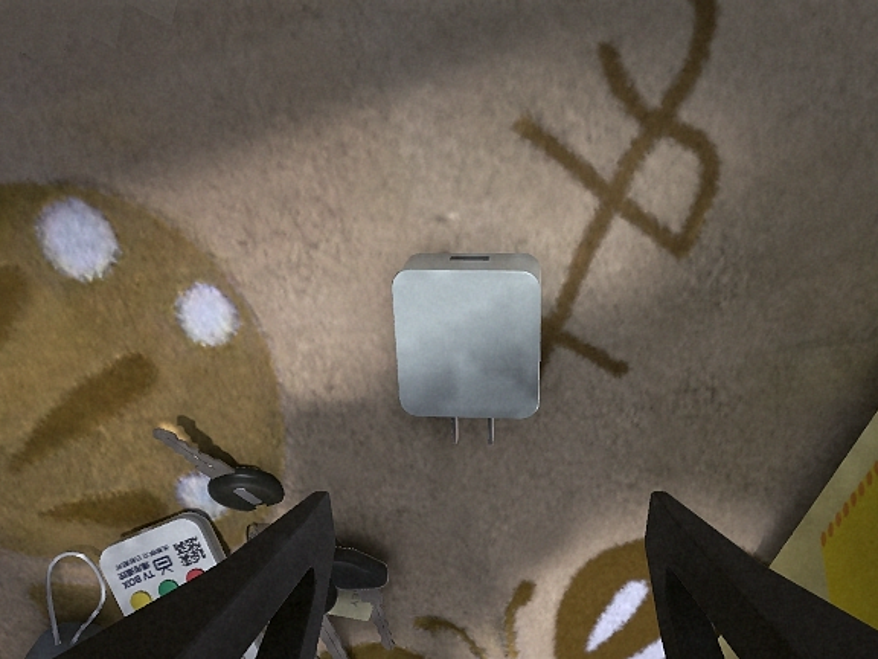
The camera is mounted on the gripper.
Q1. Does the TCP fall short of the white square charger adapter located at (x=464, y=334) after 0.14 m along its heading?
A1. no

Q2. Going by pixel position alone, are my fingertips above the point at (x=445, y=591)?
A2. Yes.

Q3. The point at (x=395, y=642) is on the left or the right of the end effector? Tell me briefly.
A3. Hmm, left.

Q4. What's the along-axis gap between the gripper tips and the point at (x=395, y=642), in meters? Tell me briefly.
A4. Close to 0.095 m.

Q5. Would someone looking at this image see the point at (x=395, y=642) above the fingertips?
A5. No.

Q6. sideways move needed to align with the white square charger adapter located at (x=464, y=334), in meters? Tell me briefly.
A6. Approximately 0.008 m left.

